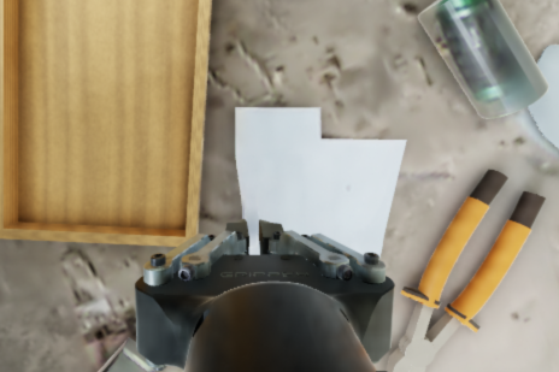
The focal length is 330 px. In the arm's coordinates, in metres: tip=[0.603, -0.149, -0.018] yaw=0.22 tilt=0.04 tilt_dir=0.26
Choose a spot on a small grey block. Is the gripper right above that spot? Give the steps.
Small grey block: pixel (127, 371)
Where the gripper would land: (246, 206)
Gap right in the image ≈ -0.099 m
Gap up in the image ≈ -0.136 m
Image right, in the arm's axes = (cos(yaw), sin(yaw)) = (cos(0.22), sin(0.22)) = (0.976, 0.218)
Image up, in the arm's axes = (-sin(yaw), cos(yaw)) = (-0.218, 0.976)
Move = gap right × image right + gap up × image up = -0.099 × (0.976, 0.218) + (-0.136) × (-0.218, 0.976) = (-0.067, -0.154) m
Target = tip + move = (0.603, -0.149) + (-0.067, -0.154) = (0.536, -0.303) m
Distance to move = √((-0.067)² + (-0.154)²) = 0.168 m
Lined up (within 0.02 m)? 0.168 ≥ 0.02, so no
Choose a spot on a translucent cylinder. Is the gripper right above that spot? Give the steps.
Translucent cylinder: pixel (469, 51)
Where the gripper would land: (246, 206)
Gap right in the image ≈ 0.163 m
Gap up in the image ≈ 0.125 m
Image right, in the arm's axes = (cos(yaw), sin(yaw)) = (cos(0.22), sin(0.22)) = (0.976, 0.218)
Image up, in the arm's axes = (-sin(yaw), cos(yaw)) = (-0.218, 0.976)
Move = gap right × image right + gap up × image up = 0.163 × (0.976, 0.218) + 0.125 × (-0.218, 0.976) = (0.132, 0.158) m
Target = tip + move = (0.603, -0.149) + (0.132, 0.158) = (0.735, 0.009) m
Distance to move = √(0.132² + 0.158²) = 0.206 m
Lined up (within 0.02 m)? 0.206 ≥ 0.02, so no
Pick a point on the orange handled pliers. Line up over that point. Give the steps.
Orange handled pliers: pixel (474, 208)
Where the gripper would land: (246, 206)
Gap right in the image ≈ 0.187 m
Gap up in the image ≈ 0.002 m
Image right, in the arm's axes = (cos(yaw), sin(yaw)) = (cos(0.22), sin(0.22)) = (0.976, 0.218)
Image up, in the arm's axes = (-sin(yaw), cos(yaw)) = (-0.218, 0.976)
Move = gap right × image right + gap up × image up = 0.187 × (0.976, 0.218) + 0.002 × (-0.218, 0.976) = (0.182, 0.043) m
Target = tip + move = (0.603, -0.149) + (0.182, 0.043) = (0.785, -0.106) m
Distance to move = √(0.182² + 0.043²) = 0.187 m
Lined up to begin with (within 0.02 m)? 0.187 ≥ 0.02, so no
